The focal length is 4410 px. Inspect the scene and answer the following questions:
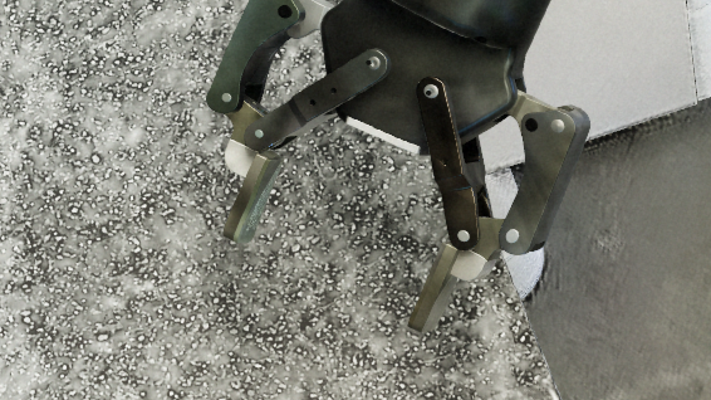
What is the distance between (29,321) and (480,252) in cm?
23.1

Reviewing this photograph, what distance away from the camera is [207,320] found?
184.3 cm

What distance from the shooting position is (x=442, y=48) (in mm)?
1720

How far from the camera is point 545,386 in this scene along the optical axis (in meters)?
1.797

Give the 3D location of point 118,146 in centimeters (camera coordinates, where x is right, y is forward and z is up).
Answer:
(-10.2, 190.6, 2.3)

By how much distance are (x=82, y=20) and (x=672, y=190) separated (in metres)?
1.042

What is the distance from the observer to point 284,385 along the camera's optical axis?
181.7 centimetres

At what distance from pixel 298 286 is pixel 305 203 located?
4.3 centimetres

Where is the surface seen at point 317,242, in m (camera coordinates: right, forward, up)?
(-0.016, 1.859, -0.018)

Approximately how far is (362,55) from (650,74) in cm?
116.5

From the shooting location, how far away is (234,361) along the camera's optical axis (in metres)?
1.828

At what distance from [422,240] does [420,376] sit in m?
0.069

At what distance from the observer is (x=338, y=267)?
184.9 centimetres

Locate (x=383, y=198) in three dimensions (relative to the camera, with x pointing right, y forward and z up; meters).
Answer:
(0.012, 1.867, 0.001)

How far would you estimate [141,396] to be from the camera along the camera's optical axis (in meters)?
1.824

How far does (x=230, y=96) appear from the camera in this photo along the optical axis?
174.3 cm

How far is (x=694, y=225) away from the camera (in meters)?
2.917
